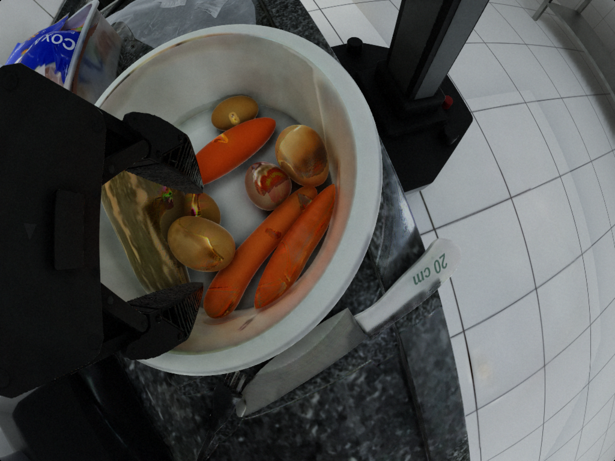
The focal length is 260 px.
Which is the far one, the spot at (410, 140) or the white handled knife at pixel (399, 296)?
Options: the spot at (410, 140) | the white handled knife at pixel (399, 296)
the spot at (410, 140)
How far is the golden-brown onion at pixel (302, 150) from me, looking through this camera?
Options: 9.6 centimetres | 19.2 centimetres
19.2 centimetres
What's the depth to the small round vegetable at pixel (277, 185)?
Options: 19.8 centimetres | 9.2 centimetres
19.8 centimetres
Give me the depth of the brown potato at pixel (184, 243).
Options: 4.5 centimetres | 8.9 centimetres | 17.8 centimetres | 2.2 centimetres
17.8 centimetres
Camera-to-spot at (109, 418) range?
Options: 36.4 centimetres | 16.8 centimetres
16.8 centimetres
